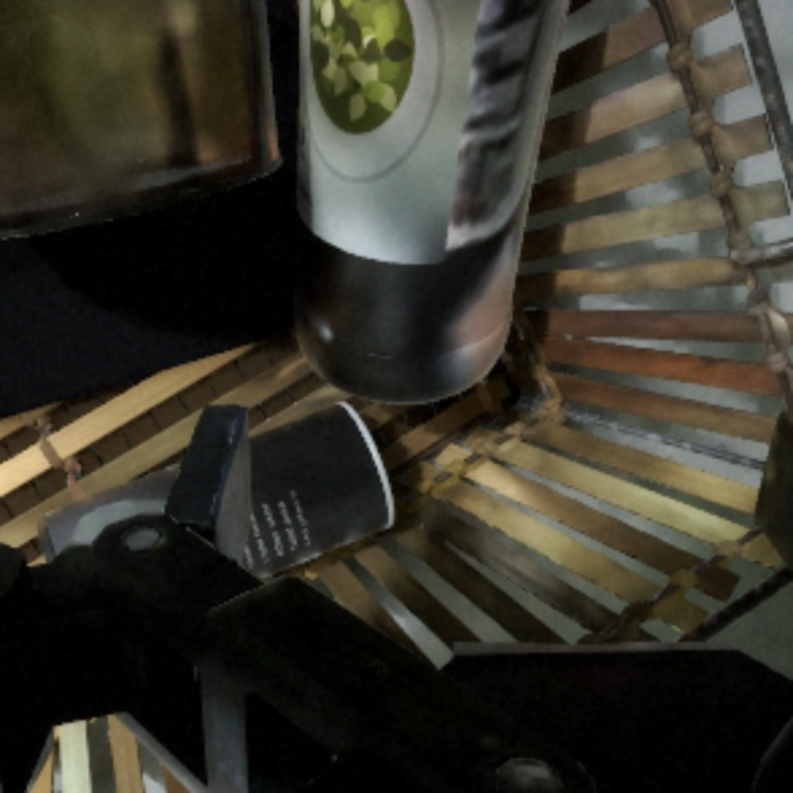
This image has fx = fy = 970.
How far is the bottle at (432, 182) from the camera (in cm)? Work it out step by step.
True size ≈ 5.5 cm
Edges: (296, 181), (530, 183)
Apparent size = √((530 - 296)² + (183 - 181)²) = 234 px
Depth = focal length · true size / apparent size = 970 · 5.5 / 234 = 22.8 cm
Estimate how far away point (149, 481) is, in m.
0.265
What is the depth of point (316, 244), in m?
0.231
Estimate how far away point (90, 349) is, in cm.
26.9
